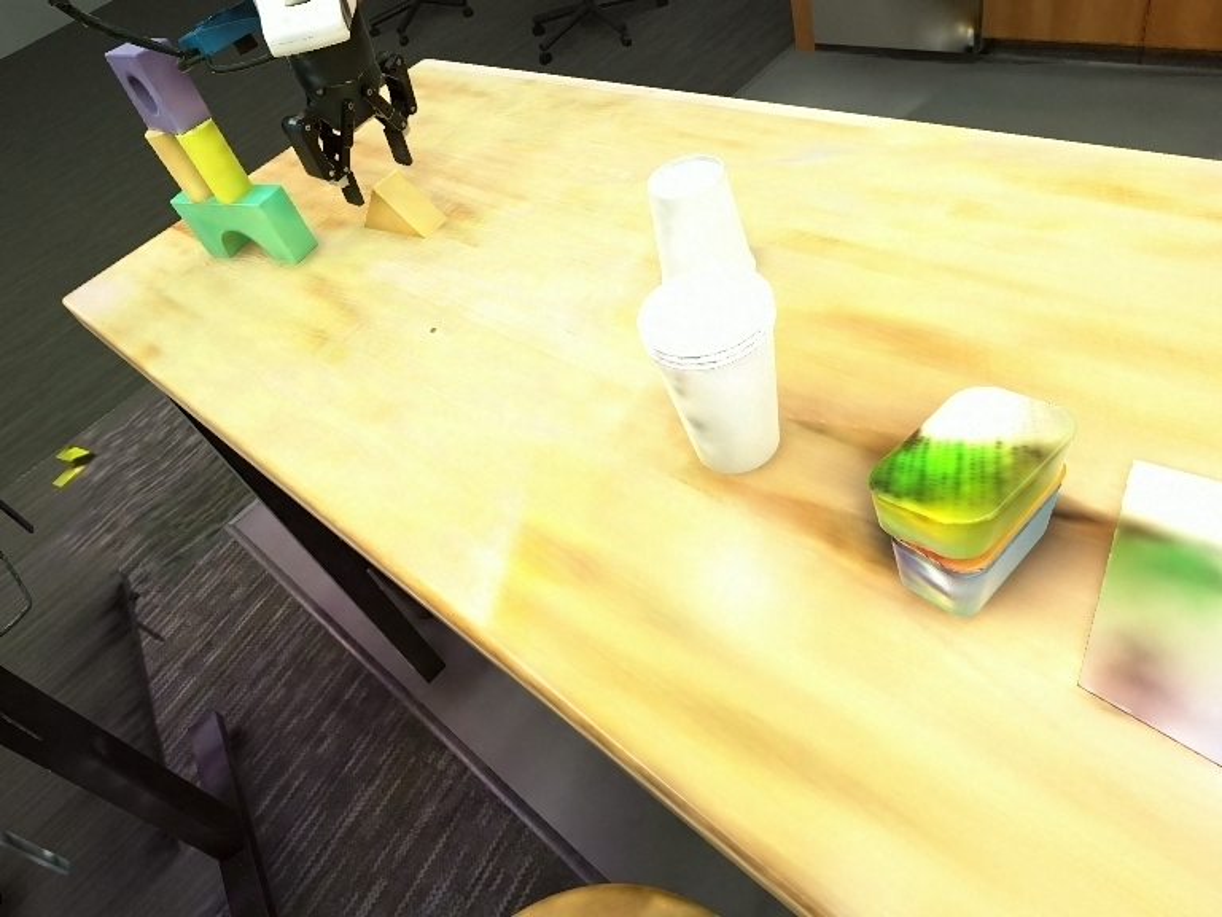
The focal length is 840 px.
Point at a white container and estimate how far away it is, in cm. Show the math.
Position in the image: (735, 416)
Opposite edges: (684, 272), (774, 452)
Apparent span = √((774 - 684)² + (452 - 272)²) = 201 px
True span ≈ 12.6 cm
Depth = focal length · true span / apparent span = 840 · 12.6 / 201 = 52.7 cm
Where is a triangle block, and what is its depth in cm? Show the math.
Position in the image: (422, 220)
Opposite edges: (372, 190), (423, 238)
Apparent span = √((423 - 372)² + (238 - 190)²) = 70 px
True span ≈ 6.9 cm
Depth = focal length · true span / apparent span = 840 · 6.9 / 70 = 82.8 cm
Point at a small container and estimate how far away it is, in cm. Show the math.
Position in the image: (963, 518)
Opposite edges: (906, 545), (1033, 398)
Apparent span = √((1033 - 906)² + (545 - 398)²) = 194 px
True span ≈ 9.2 cm
Depth = focal length · true span / apparent span = 840 · 9.2 / 194 = 39.8 cm
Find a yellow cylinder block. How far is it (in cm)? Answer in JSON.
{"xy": [221, 172], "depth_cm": 84.1}
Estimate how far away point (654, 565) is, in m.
0.503
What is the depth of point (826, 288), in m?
0.629
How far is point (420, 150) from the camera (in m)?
1.007
